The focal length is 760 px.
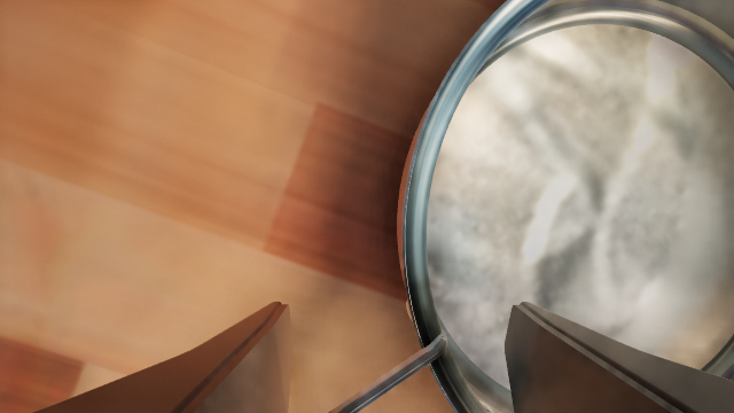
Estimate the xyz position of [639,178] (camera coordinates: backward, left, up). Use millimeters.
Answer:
(-157, -56, 6)

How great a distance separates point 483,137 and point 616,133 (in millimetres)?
29

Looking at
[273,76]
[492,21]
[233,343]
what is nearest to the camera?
[233,343]

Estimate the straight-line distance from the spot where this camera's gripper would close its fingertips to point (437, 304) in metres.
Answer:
0.028

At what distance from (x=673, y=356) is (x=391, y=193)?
2.77 inches

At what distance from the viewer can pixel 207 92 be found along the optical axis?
0.139 m

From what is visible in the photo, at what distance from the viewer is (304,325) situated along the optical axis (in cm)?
14.5

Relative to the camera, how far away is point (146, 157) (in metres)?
0.138

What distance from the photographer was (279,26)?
0.141 m

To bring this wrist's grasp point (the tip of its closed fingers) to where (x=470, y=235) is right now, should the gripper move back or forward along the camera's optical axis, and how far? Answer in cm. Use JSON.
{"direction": "forward", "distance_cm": 2.7}

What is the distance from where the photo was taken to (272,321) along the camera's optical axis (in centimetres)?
10.3

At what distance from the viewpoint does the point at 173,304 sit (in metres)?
0.140

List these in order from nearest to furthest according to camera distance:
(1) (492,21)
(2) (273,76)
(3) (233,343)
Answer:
(3) (233,343) → (1) (492,21) → (2) (273,76)

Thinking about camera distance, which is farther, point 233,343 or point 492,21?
point 492,21

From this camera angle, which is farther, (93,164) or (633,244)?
(633,244)

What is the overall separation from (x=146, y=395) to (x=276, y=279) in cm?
7.9

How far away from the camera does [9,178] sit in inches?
5.25

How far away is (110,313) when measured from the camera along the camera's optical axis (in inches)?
5.43

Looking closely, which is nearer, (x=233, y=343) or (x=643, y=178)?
(x=233, y=343)

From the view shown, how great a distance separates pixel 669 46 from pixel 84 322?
0.127 m

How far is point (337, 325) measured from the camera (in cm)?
14.6

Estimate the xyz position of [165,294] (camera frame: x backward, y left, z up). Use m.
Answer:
(-0.140, 0.037, -0.016)

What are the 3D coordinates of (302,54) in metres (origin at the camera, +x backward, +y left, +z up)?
(-0.142, 0.012, 0.028)

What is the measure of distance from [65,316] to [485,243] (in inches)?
3.15

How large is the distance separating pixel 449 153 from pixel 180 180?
51 mm

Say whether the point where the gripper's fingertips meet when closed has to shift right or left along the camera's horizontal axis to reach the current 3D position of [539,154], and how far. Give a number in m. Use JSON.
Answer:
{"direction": "right", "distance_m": 0.029}

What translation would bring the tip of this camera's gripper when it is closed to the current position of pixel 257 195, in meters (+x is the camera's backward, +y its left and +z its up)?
(-0.019, 0.026, 0.021)
